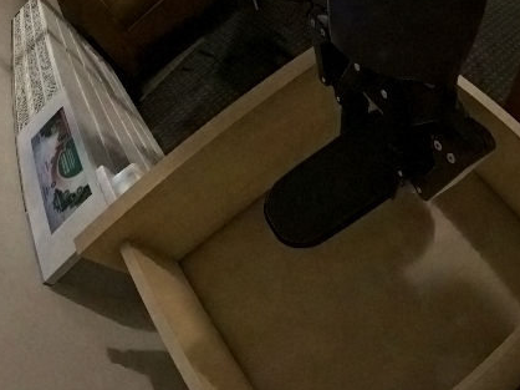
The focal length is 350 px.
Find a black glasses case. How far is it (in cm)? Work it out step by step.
Position in the image: (362, 170)
Endpoints: (313, 153), (359, 218)
Span in the image = √((359 - 313)² + (218 - 153)²) = 80 px
Actual span ≈ 5.9 cm
Depth = focal length · actual span / span in the image = 350 · 5.9 / 80 = 25.8 cm
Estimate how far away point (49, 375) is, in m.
0.278
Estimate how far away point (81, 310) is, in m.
0.397
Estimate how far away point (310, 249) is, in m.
0.332
